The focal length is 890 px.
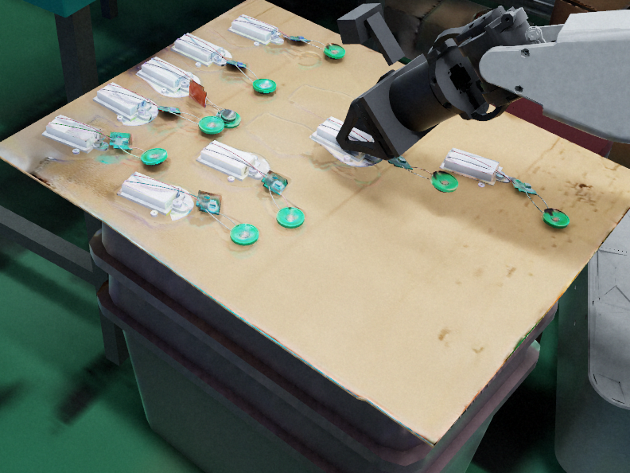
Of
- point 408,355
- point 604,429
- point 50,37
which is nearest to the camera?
point 408,355

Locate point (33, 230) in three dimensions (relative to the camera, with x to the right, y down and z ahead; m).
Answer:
(-0.457, -0.010, 1.427)

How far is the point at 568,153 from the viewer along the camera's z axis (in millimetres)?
1016

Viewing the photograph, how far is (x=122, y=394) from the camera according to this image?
4.794 feet

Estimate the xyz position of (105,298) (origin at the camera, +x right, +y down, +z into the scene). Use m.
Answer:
(-0.288, 0.085, 1.215)

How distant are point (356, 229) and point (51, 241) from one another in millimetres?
691

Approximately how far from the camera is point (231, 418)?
117.6 cm

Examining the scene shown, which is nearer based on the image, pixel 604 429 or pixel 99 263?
pixel 99 263

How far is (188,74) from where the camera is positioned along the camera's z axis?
42.56 inches

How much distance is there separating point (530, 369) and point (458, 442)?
0.542 feet

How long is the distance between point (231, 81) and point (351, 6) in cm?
144.4

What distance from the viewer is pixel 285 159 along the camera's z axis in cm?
97.7

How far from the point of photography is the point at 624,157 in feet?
6.173

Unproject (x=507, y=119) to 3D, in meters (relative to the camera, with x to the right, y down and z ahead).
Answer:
(0.229, -0.138, 1.057)

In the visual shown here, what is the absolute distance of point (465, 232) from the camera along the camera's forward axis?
908mm

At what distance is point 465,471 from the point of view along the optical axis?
1.401 m

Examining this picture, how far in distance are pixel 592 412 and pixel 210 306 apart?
1.841 feet

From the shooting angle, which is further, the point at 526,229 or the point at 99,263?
the point at 99,263

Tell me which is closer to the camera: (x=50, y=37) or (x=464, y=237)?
(x=464, y=237)

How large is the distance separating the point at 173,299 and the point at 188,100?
0.799 feet

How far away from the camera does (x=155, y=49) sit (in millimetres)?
2222

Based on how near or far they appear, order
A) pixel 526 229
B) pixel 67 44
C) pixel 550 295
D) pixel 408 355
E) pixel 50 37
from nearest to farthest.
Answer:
pixel 408 355 < pixel 550 295 < pixel 526 229 < pixel 67 44 < pixel 50 37

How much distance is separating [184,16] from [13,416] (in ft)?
4.215
